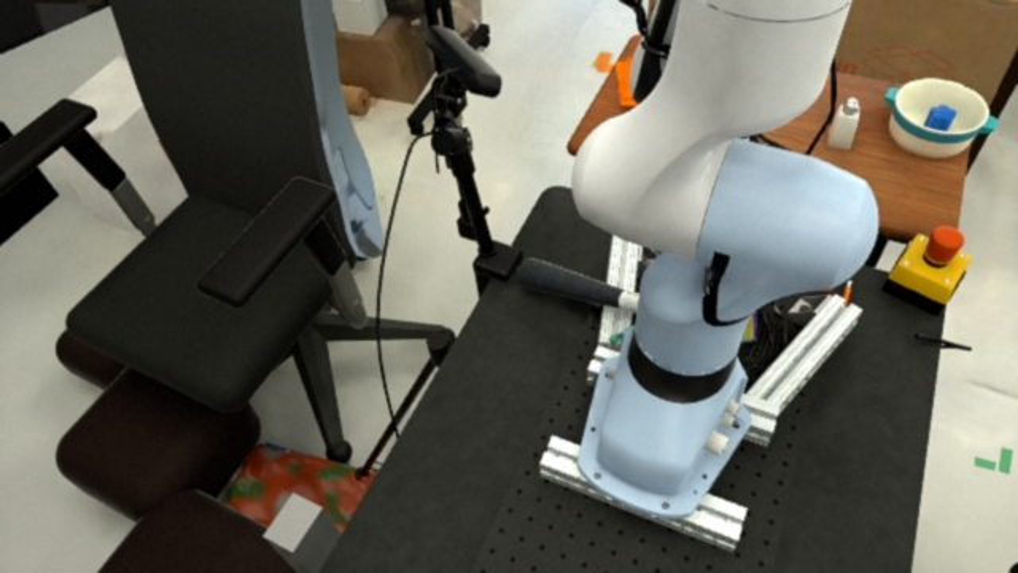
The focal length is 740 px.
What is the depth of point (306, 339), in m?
1.800
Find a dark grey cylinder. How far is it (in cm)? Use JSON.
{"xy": [608, 295], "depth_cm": 97.0}
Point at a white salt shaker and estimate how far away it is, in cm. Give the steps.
Pixel: (845, 116)
Edges: (837, 147), (851, 99)
Apparent span = √((851 − 837)² + (147 − 99)²) = 50 px
Physical span ≈ 8.2 cm
Depth = focal length × physical span ÷ apparent span = 740 × 8.2 ÷ 50 = 121.4 cm
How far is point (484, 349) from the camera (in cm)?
103.2
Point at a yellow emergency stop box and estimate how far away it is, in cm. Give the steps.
Pixel: (926, 287)
Edges: (909, 303), (954, 228)
Apparent span = √((954 − 909)² + (303 − 228)²) = 87 px
Physical span ≈ 11.6 cm
Depth = focal length × physical span ÷ apparent span = 740 × 11.6 ÷ 87 = 98.7 cm
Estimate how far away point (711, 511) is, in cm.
82.5
